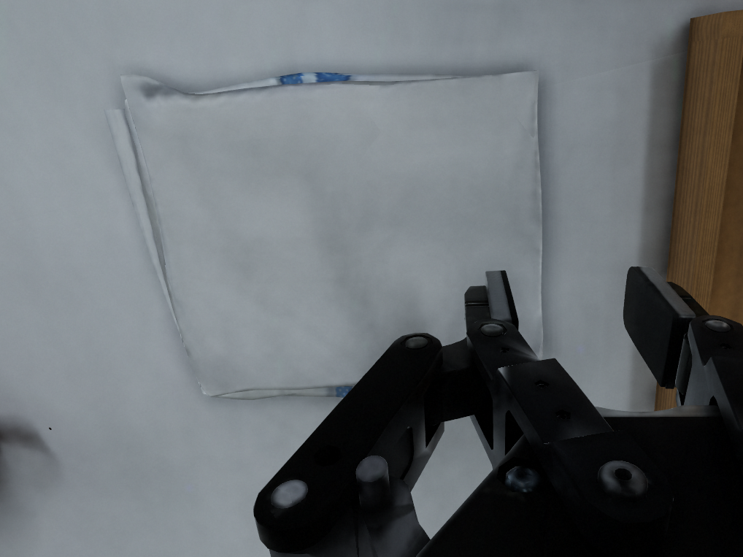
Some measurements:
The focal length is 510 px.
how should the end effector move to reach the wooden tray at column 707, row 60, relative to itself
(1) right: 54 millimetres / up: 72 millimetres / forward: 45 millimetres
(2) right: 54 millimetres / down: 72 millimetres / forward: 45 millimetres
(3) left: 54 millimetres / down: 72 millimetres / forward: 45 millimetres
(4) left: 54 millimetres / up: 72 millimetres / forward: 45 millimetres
1
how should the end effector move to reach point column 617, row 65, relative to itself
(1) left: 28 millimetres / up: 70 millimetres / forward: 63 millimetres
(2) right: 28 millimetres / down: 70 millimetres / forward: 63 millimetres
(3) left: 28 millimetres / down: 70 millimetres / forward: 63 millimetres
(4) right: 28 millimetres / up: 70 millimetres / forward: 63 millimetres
4
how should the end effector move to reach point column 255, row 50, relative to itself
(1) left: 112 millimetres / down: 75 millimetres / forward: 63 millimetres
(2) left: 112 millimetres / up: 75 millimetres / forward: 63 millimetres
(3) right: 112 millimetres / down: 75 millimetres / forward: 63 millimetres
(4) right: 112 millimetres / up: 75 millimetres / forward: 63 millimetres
2
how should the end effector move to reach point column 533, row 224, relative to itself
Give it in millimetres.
left: 1 millimetre / up: 8 millimetres / forward: 56 millimetres
